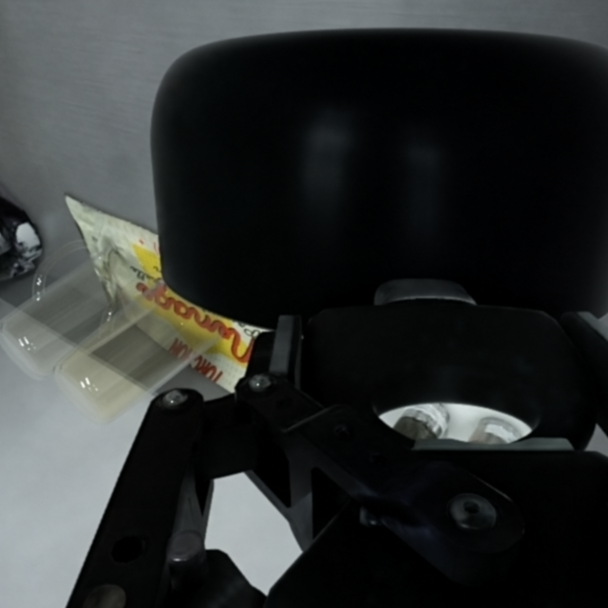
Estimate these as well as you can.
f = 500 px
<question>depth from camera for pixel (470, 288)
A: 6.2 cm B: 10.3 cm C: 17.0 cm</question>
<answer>C</answer>
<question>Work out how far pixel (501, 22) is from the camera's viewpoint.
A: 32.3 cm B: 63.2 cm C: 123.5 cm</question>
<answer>A</answer>
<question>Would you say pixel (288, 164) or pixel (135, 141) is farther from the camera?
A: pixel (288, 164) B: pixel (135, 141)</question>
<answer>B</answer>
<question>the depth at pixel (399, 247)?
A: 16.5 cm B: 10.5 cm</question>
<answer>A</answer>
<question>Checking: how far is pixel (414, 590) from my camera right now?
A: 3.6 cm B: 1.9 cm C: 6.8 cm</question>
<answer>C</answer>
